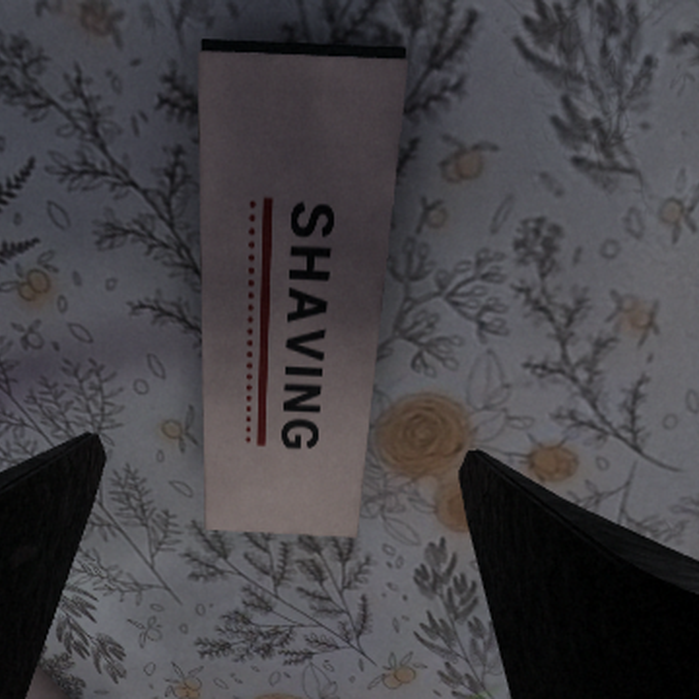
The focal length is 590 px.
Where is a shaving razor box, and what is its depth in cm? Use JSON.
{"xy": [309, 123], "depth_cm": 16.4}
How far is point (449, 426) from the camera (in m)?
0.238
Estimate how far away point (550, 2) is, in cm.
18.1
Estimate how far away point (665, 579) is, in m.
0.075
